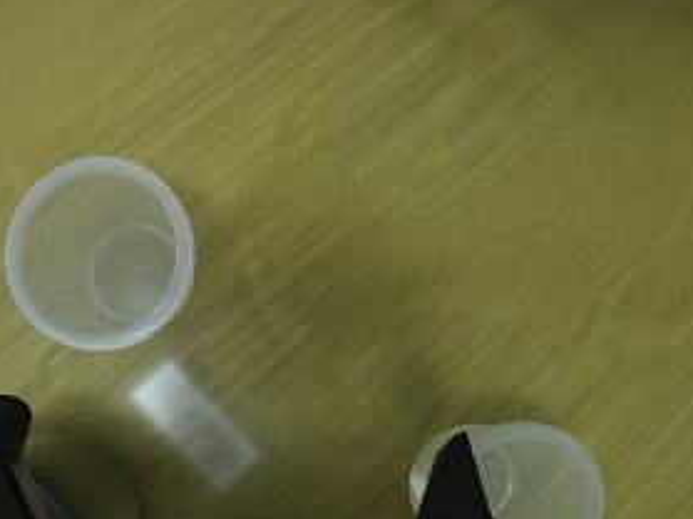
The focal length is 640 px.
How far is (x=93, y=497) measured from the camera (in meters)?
0.18

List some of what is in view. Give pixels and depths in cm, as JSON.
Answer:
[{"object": "clear sample jar", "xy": [95, 286], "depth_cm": 17.2}]

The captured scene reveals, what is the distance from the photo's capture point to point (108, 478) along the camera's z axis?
199 mm

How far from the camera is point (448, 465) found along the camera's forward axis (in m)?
0.12

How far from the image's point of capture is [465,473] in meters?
0.12

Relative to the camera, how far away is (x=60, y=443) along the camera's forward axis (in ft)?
0.66

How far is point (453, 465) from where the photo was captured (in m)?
0.12

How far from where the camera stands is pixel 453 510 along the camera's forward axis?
0.358 ft
